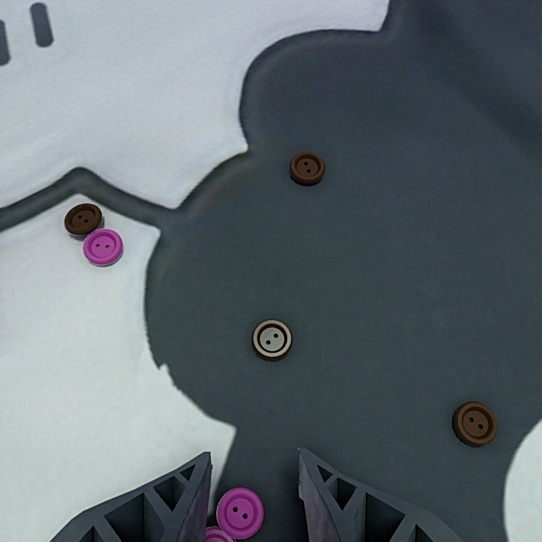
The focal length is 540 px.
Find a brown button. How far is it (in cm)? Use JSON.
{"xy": [79, 225], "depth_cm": 15.6}
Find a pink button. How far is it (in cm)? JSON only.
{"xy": [232, 524], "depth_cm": 12.8}
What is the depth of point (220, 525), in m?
0.126
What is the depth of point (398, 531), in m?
0.075
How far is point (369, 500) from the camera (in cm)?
8.9
